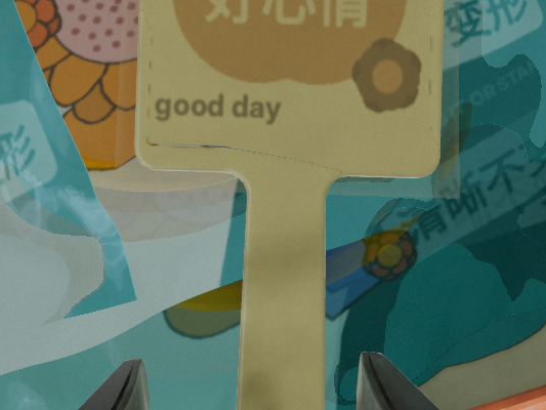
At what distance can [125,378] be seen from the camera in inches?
3.51

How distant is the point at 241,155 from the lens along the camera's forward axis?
0.436 ft

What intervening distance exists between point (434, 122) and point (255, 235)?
5.2cm

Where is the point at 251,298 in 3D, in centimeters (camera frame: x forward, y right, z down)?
(13.3, -0.5, 2.3)

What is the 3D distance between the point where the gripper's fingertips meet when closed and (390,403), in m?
0.029

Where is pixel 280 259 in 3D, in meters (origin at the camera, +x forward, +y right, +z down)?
(0.133, 0.002, 0.013)

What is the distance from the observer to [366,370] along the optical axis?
91 millimetres

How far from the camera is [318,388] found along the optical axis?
5.24 inches

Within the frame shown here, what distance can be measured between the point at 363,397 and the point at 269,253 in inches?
1.94

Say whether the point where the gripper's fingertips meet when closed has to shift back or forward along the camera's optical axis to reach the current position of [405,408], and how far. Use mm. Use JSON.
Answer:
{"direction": "back", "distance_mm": 21}

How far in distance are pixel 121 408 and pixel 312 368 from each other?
0.208 ft

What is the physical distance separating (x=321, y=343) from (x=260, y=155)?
1.89 inches

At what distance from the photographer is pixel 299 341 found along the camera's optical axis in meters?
0.133

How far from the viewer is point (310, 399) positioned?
133mm

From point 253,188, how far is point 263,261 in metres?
0.018

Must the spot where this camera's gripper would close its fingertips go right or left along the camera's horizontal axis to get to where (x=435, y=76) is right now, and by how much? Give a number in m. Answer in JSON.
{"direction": "right", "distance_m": 0.044}

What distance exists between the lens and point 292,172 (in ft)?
0.438

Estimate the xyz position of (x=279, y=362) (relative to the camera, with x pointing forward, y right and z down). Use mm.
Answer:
(133, 1, 38)

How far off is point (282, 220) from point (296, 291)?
0.057 feet

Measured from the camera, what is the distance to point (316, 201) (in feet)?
0.438

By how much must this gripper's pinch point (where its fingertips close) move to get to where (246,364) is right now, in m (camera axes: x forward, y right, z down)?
(0.033, -0.002, 0.005)

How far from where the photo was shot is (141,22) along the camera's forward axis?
0.133 metres
